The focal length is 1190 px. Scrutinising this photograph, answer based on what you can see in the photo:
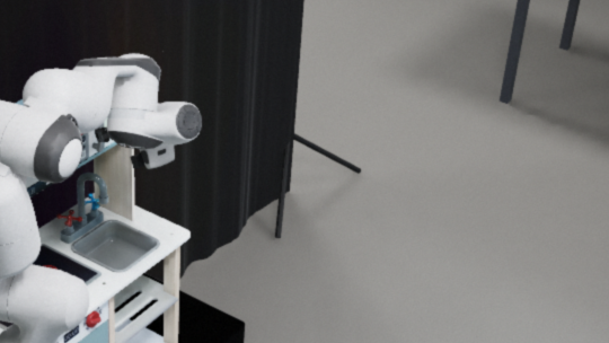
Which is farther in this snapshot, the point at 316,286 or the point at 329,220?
the point at 329,220

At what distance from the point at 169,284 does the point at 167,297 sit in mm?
32

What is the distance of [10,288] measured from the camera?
2.098 meters

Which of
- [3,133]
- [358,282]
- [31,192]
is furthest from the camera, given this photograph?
[358,282]

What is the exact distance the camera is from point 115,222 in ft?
9.622

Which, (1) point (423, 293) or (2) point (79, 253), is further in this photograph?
(1) point (423, 293)

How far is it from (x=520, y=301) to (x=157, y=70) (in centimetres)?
212.4

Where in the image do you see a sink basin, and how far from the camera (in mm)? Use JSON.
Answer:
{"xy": [112, 247], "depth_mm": 2936}

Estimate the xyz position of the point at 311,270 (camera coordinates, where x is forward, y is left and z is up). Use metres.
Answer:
(4.141, -0.026, -0.344)

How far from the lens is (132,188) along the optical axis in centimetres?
289.2

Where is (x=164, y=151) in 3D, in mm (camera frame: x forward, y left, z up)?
(2463, 292, 41)

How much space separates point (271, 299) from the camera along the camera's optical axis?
3.990 meters

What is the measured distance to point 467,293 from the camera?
4.091 meters

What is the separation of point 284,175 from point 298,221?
180 millimetres

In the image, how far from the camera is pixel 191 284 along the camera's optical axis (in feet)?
13.206

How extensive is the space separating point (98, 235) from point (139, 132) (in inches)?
26.66

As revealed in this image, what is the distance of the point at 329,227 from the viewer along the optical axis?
436.7cm

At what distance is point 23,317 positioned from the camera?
2.104 metres
